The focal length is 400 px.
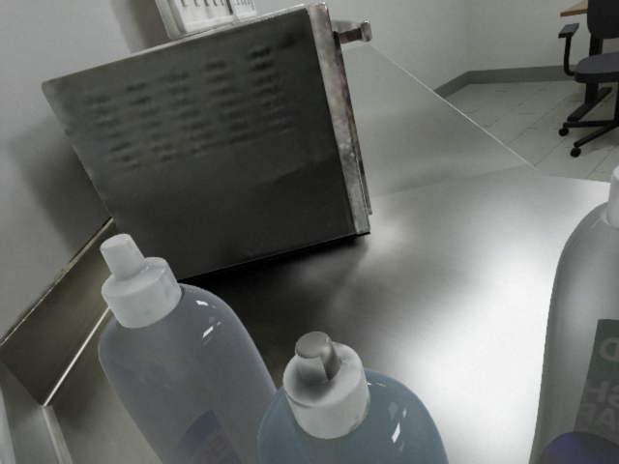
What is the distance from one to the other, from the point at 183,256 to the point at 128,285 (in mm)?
446

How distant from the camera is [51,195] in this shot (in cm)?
57.1

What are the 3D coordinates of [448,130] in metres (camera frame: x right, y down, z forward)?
(0.323, -0.237, 0.940)

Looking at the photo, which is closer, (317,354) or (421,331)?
(317,354)

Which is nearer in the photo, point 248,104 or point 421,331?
point 421,331

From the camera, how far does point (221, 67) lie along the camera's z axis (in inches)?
18.72

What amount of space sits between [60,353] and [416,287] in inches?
18.12

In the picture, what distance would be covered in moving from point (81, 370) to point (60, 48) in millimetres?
509

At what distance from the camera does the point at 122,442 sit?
40.7 centimetres

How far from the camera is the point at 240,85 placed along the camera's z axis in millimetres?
487

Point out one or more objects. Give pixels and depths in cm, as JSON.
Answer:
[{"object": "toaster oven", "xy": [173, 116], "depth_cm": 49.7}, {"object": "soap bottle", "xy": [164, 380], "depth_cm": 15.9}]

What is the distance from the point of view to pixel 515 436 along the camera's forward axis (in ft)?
1.051

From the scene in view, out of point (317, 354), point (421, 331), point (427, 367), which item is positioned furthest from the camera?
point (421, 331)

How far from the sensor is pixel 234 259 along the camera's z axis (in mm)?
602

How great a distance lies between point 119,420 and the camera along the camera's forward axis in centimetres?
43.2

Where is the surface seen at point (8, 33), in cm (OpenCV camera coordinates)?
(-41.3, -27.2, 55.4)

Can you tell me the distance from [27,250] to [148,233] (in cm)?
14.4

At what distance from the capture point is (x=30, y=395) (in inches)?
18.10
